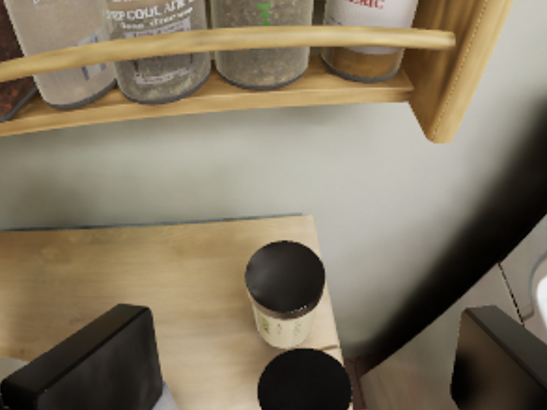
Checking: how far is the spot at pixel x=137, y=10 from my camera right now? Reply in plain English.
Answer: The distance from the camera to the spot at pixel x=137, y=10 is 119 millimetres.
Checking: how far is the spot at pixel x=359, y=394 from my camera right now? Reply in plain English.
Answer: The distance from the camera to the spot at pixel x=359, y=394 is 1068 millimetres.
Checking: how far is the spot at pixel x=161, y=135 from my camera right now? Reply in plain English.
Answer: The distance from the camera to the spot at pixel x=161, y=135 is 272 millimetres.
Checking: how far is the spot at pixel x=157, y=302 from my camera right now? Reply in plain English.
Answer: The distance from the camera to the spot at pixel x=157, y=302 is 317 millimetres.
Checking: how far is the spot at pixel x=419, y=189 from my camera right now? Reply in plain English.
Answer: The distance from the camera to the spot at pixel x=419, y=189 is 366 millimetres.
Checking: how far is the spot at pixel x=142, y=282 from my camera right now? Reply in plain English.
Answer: The distance from the camera to the spot at pixel x=142, y=282 is 328 millimetres.
